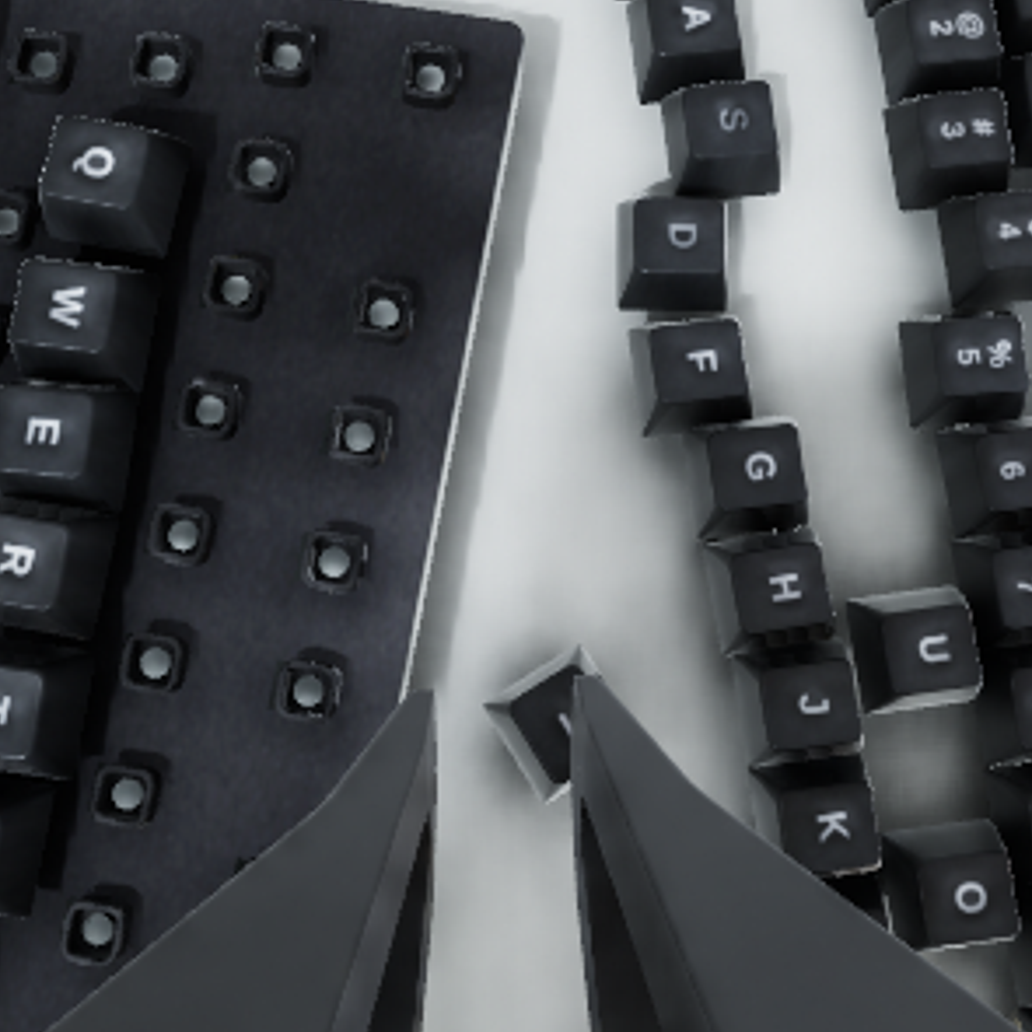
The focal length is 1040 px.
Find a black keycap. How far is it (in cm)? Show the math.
Position in the image: (683, 22)
Edges: (630, 47), (740, 31)
Size in pixels = √((740 − 630)² + (47 − 31)²) = 111 px
True size ≈ 1.8 cm
Distance = focal length × true size / size in pixels = 1040 × 1.8 / 111 = 16.9 cm
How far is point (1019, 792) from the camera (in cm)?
15.7
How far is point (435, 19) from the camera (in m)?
0.163
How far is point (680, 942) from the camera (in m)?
0.067
